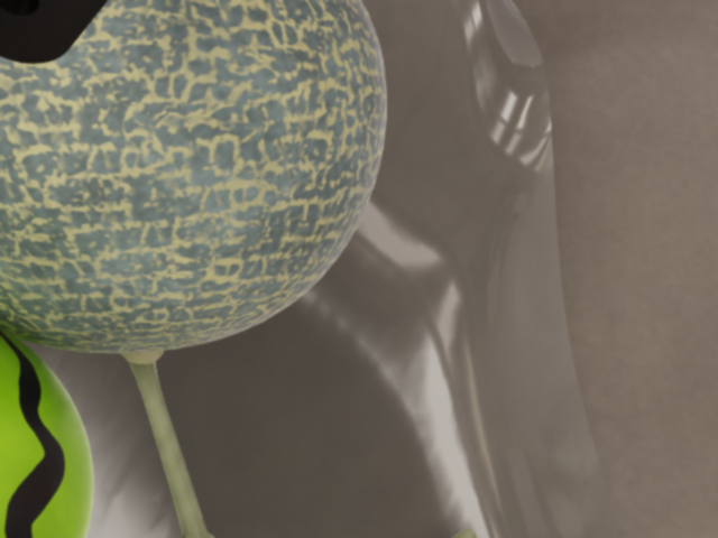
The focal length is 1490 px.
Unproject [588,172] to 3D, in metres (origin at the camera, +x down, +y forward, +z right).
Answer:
(-0.028, 0.435, 0.067)

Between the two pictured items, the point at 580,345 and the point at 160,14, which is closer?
the point at 160,14

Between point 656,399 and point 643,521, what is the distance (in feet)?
0.115

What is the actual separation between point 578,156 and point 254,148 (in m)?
0.154

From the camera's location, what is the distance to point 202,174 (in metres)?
0.307

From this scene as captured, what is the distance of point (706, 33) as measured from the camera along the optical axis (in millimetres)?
463

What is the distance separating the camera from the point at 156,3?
303mm

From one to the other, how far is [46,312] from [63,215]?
2.8 centimetres

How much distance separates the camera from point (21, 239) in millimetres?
311

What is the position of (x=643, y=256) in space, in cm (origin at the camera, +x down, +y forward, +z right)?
(-0.4, 42.2, 8.0)

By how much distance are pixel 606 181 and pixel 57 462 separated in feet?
0.628

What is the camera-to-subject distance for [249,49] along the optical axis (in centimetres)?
30.9

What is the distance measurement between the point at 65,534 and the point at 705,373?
0.181 metres

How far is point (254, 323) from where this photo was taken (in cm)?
35.1

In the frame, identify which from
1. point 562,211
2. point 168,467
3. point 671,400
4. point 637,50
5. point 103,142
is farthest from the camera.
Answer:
point 637,50

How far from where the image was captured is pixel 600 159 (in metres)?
0.437

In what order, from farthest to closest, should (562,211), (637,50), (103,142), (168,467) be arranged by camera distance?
(637,50), (562,211), (168,467), (103,142)

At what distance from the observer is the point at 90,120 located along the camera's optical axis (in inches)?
11.81

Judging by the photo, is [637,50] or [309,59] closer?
[309,59]

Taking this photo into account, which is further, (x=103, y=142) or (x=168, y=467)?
(x=168, y=467)

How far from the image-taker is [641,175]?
43.5 cm

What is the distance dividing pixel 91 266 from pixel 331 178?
0.184 ft

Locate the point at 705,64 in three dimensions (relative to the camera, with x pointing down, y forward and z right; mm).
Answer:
(-63, 456, 106)
